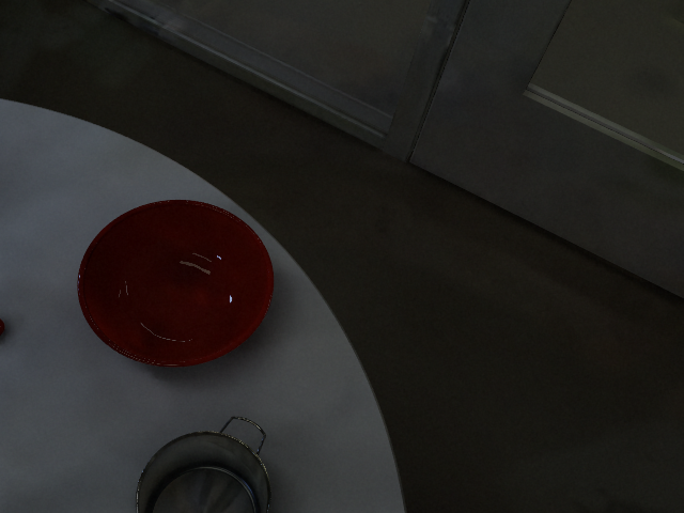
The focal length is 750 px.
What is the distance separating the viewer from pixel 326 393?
2.171ft

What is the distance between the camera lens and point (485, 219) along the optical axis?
1.764 meters

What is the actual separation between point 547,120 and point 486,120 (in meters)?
0.133

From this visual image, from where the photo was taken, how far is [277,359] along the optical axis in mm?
671

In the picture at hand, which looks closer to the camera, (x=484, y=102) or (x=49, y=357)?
(x=49, y=357)

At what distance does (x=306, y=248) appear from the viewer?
1633 mm

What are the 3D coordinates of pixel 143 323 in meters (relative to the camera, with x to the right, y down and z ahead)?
(-0.175, 0.059, 0.663)

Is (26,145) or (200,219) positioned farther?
(26,145)

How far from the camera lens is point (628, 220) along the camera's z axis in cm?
163.0

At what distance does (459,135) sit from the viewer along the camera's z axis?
167.5cm

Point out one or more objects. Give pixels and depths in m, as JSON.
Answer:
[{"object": "tall steel pot", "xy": [198, 467], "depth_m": 0.607}, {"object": "red bowl", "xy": [201, 292], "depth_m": 0.689}]

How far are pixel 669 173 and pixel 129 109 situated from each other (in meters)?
1.193

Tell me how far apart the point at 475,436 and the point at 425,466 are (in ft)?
0.397

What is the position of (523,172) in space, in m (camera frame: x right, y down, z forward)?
(0.402, -0.186, 1.669)

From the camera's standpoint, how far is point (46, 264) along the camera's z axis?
2.243 feet

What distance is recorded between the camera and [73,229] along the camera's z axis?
27.89 inches

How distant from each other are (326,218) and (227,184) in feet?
0.777
